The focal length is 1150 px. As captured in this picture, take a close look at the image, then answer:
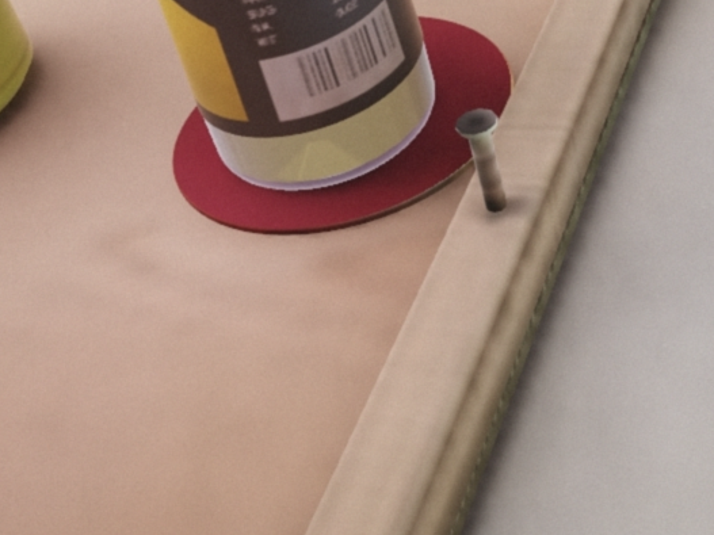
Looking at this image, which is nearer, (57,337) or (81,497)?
(81,497)

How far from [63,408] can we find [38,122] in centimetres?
12.3

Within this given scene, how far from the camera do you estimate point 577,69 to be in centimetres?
26.3

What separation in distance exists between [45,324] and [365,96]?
0.305ft

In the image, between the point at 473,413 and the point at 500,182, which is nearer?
the point at 473,413

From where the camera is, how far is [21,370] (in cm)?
26.3

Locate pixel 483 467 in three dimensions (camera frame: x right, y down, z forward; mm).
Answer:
(23, 37, 213)

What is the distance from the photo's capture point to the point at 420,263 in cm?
25.4

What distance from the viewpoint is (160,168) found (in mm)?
308

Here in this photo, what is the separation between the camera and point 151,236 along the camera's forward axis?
0.287m

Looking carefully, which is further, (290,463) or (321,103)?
(321,103)

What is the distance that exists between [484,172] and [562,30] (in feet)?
0.216

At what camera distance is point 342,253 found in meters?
0.263

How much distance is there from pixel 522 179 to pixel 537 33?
8.1 centimetres

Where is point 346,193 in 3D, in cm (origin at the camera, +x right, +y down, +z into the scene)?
(-0.3, -1.8, 27.5)

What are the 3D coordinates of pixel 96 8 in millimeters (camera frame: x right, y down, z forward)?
(-89, -88, 389)

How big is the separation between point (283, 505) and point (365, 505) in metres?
0.029

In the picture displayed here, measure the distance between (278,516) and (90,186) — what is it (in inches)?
5.20

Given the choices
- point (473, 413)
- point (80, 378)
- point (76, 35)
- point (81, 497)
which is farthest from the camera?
point (76, 35)

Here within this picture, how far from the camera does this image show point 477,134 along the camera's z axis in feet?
0.720

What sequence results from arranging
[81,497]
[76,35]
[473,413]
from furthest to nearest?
[76,35]
[81,497]
[473,413]

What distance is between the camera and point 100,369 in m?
0.256

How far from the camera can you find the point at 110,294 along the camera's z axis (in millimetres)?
274
